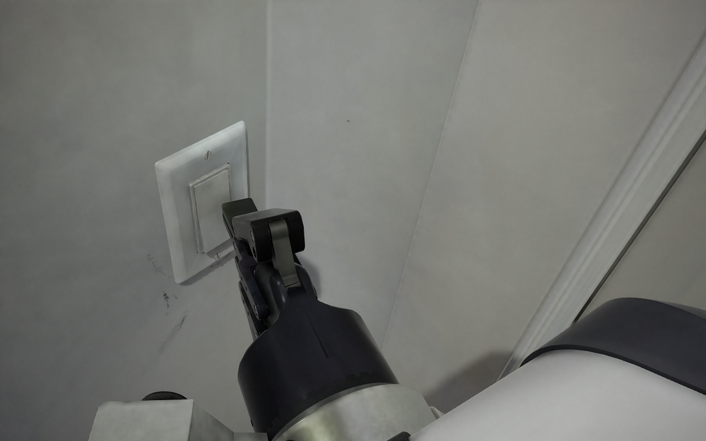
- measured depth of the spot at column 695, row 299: 356 mm
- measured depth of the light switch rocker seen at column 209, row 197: 374 mm
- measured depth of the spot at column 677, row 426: 105 mm
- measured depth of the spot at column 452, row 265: 315 mm
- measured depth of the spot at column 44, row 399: 370 mm
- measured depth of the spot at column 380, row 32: 284 mm
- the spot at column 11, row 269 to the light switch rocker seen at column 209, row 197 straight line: 125 mm
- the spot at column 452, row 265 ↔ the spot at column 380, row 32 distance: 134 mm
